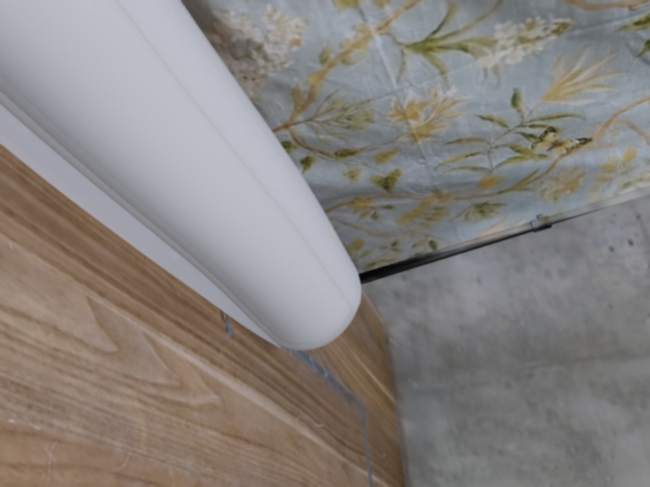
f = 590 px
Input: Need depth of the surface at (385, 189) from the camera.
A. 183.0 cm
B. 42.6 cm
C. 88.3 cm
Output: C. 88.3 cm
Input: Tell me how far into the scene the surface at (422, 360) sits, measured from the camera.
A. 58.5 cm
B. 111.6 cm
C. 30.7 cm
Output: B. 111.6 cm
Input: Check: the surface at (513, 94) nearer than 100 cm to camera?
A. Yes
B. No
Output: A. Yes
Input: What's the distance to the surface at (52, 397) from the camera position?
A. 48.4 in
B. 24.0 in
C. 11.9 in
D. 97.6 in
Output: C. 11.9 in
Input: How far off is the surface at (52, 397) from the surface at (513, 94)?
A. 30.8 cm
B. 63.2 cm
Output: B. 63.2 cm
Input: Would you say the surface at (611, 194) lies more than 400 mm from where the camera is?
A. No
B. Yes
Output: B. Yes
